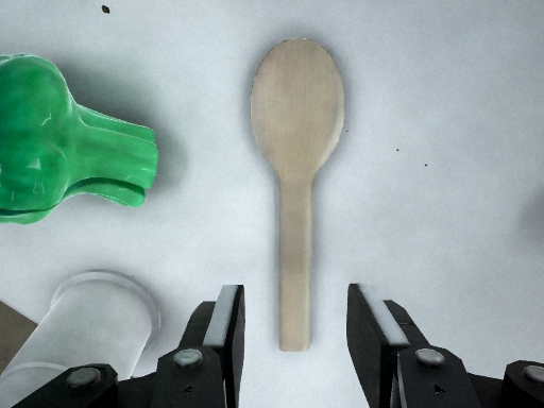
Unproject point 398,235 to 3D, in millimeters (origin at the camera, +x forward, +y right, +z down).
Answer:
(165, 51, 13)

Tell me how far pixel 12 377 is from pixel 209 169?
9.2 cm

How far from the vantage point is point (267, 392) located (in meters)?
0.197

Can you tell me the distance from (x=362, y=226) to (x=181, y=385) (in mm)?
107

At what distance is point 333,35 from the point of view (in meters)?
0.137

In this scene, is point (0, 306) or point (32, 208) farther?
point (0, 306)

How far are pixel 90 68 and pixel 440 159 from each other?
130 mm

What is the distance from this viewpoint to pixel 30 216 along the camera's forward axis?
0.372ft

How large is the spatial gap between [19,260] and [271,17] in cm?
14.0

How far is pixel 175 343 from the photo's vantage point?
18.6 centimetres

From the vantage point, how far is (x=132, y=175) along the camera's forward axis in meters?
0.133

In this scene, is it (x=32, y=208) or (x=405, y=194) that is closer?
(x=32, y=208)

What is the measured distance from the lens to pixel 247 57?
140 mm

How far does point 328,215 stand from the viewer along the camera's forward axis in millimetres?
162

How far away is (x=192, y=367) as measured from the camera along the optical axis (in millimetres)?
78

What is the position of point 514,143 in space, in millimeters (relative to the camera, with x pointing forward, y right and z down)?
(151, 90, -22)

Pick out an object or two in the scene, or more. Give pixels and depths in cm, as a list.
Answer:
- wooden spoon (311, 112): 14.4 cm

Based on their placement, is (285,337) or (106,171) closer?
(106,171)
